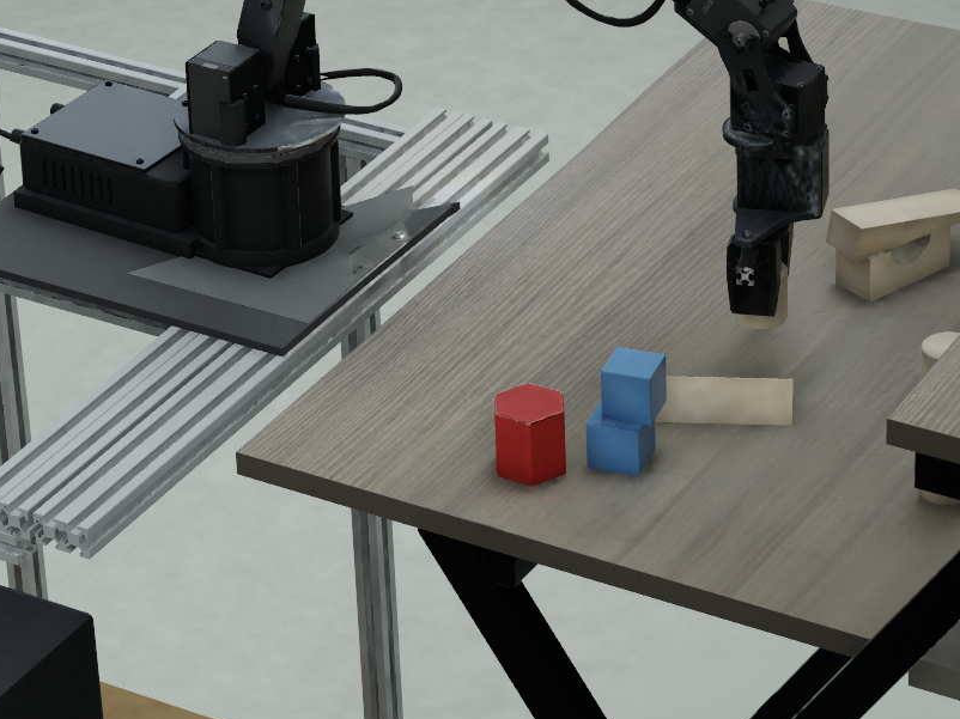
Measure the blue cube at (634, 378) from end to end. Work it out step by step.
True size ≈ 3.9 cm
Edges: (628, 422), (639, 350)
Apparent size = sqrt((639 - 628)^2 + (422 - 350)^2) = 73 px
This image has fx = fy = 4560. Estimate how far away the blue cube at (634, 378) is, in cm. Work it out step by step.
Depth = focal length * true size / apparent size = 4560 * 3.9 / 73 = 243.6 cm
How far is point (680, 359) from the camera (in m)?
2.569
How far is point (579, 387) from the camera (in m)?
2.551
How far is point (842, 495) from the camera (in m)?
2.439
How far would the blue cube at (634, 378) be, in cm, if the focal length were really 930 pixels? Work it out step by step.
Depth = focal length * true size / apparent size = 930 * 3.9 / 73 = 49.7 cm
